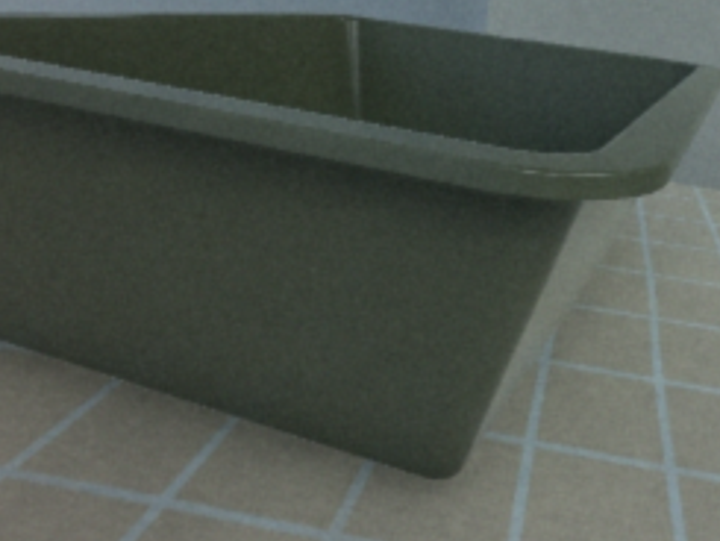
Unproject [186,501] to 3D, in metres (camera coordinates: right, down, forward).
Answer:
(-0.037, 0.051, 0.191)

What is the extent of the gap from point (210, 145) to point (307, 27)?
0.263m

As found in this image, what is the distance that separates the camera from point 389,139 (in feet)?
0.456

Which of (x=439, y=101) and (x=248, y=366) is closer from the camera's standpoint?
(x=248, y=366)

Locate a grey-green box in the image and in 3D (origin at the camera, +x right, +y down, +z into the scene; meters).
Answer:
[186,210], at (-0.039, -0.015, 0.189)

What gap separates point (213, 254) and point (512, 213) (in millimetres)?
79

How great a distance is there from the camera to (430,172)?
5.25 inches

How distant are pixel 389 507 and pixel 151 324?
0.260 ft

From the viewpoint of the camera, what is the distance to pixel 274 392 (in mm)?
206

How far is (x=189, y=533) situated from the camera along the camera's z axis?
18.2 centimetres

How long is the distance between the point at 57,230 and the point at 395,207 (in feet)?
0.336

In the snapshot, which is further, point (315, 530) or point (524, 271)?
point (315, 530)

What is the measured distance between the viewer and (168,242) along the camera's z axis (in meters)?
0.197

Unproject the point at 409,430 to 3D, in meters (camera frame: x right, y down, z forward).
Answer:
(0.013, 0.038, 0.188)

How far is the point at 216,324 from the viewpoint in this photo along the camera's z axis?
204 mm

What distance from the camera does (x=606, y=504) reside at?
18.7 cm

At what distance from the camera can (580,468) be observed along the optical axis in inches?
7.86

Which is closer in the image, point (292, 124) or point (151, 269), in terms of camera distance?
point (292, 124)
